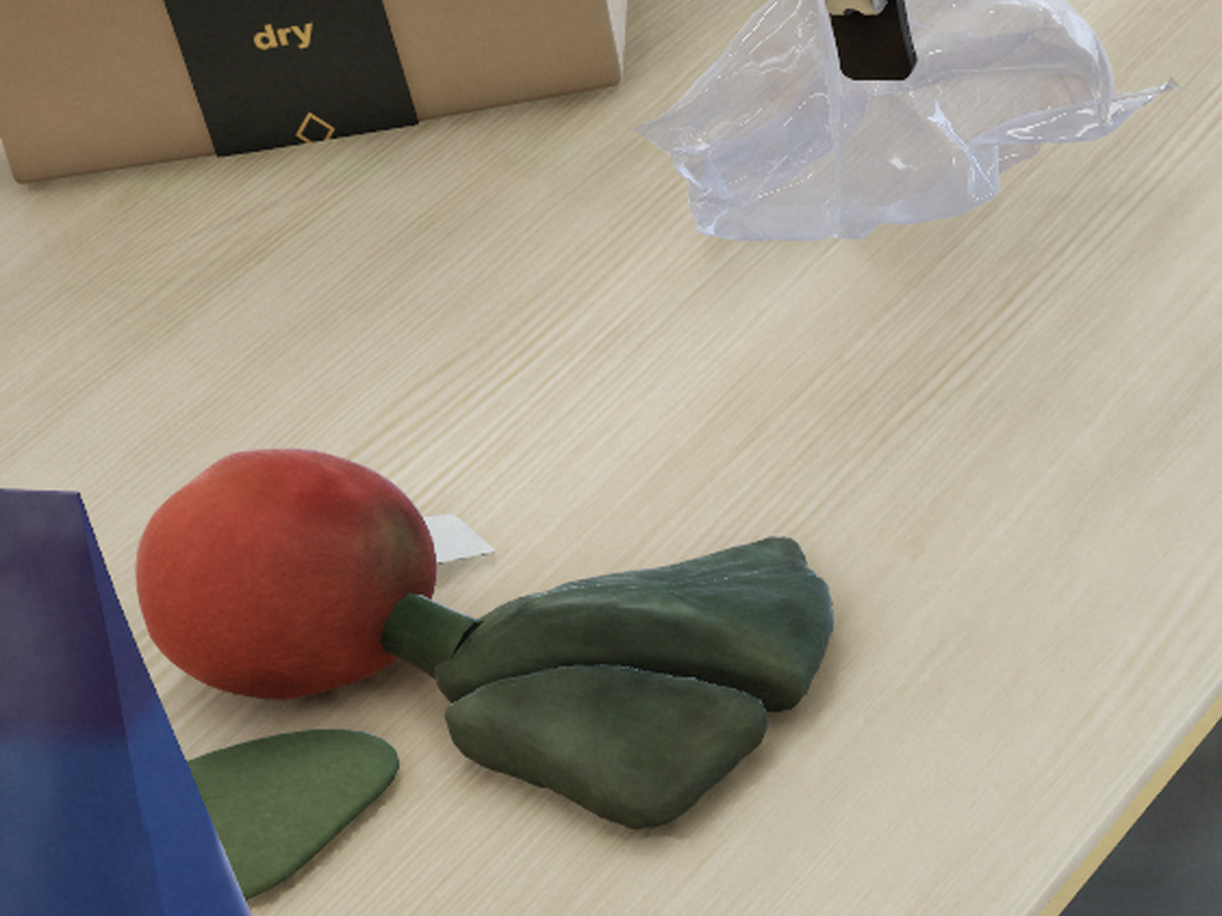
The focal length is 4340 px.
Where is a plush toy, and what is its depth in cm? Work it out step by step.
Location: (634, 684)
Endpoints: (134, 577), (800, 700)
Apparent size = sqrt((800 - 134)**2 + (700 - 577)**2) = 677 px
True size ~ 17.9 cm
Distance = focal length * true size / apparent size = 4340 * 17.9 / 677 = 114.8 cm
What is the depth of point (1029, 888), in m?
1.05
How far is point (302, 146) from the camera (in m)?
1.46
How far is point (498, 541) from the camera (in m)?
1.22
